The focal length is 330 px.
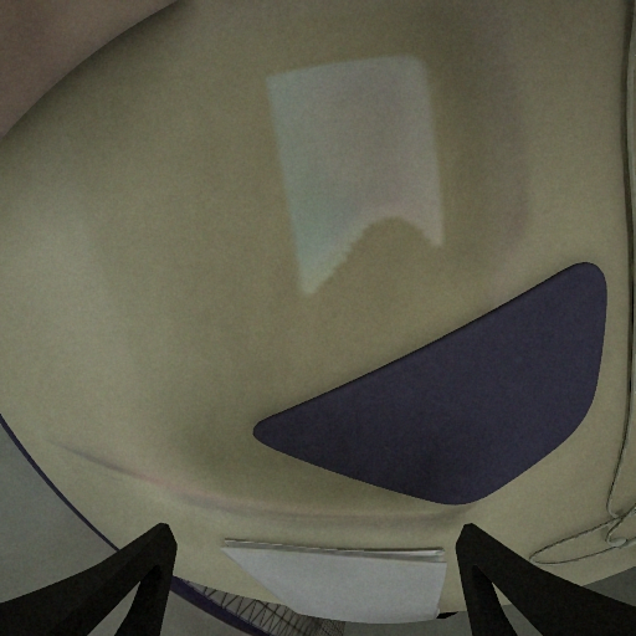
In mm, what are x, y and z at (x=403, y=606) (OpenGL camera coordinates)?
(83, -280, -224)

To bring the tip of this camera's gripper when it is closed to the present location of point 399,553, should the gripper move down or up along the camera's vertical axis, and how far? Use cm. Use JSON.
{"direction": "down", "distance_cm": 8.3}

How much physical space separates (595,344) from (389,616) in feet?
1.160

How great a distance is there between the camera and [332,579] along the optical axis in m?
0.208

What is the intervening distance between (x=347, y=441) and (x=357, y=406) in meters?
0.021

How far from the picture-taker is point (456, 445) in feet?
0.402

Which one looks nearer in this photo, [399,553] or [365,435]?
[365,435]

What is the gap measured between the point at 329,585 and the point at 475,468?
7.55 inches

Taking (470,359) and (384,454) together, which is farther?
(384,454)

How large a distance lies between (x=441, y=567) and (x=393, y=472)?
0.360 feet

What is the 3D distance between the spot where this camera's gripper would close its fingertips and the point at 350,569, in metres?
0.151

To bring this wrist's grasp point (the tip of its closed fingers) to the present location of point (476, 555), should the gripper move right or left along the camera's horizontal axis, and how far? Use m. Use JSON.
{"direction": "right", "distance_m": 0.050}

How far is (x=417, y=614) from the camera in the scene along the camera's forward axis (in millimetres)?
237

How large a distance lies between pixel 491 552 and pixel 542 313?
0.249 ft

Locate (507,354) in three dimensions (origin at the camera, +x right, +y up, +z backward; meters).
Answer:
(0.065, -0.013, -0.100)

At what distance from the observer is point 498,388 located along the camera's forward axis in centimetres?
10.6

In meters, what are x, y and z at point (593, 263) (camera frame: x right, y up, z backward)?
(0.092, 0.018, -0.082)

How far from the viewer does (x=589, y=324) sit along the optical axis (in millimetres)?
88

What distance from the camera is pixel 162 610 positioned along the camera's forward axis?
6.8cm

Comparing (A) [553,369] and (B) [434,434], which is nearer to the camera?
(A) [553,369]

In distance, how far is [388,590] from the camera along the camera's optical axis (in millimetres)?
202

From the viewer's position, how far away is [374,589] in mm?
205

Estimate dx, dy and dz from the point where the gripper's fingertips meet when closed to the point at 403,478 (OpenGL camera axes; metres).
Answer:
(0.040, 0.000, -0.048)

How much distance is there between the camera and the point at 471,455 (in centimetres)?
12.4

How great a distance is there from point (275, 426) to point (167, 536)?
6.4 cm
